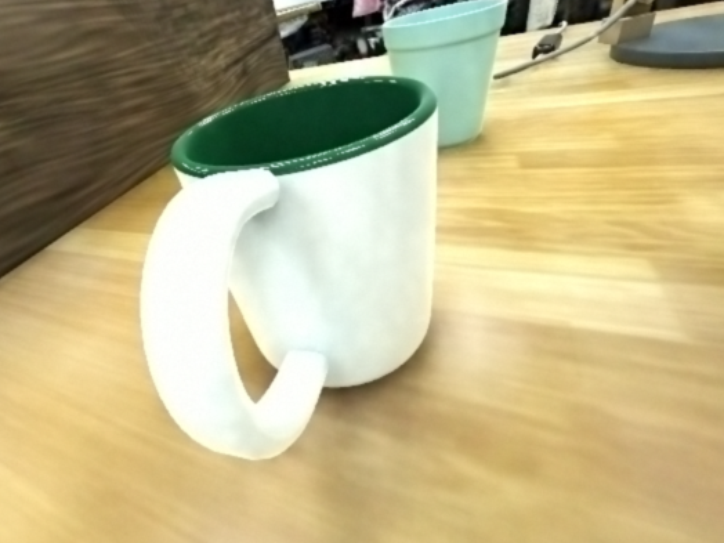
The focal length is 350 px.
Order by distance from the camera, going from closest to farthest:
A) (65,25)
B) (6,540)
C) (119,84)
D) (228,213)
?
(228,213) < (6,540) < (65,25) < (119,84)

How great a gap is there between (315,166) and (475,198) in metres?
0.158

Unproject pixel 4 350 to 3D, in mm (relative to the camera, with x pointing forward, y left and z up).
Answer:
(147, 177, -38)

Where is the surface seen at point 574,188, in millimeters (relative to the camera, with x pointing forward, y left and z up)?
(204, -105, 46)

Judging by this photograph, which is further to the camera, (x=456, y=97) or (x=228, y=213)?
(x=456, y=97)

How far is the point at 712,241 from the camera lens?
0.542 feet

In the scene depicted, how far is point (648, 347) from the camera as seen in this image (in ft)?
0.430

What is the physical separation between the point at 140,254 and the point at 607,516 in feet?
0.746

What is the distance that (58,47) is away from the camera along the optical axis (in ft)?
0.665

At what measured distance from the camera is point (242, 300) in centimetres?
10.0

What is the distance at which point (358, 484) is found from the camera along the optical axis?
0.104 meters

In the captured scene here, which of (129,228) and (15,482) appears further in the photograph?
(129,228)

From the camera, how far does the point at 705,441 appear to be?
110mm

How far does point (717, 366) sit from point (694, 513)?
1.82 inches

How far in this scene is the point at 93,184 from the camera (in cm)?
24.3

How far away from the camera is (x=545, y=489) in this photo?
103 millimetres

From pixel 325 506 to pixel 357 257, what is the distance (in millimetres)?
67
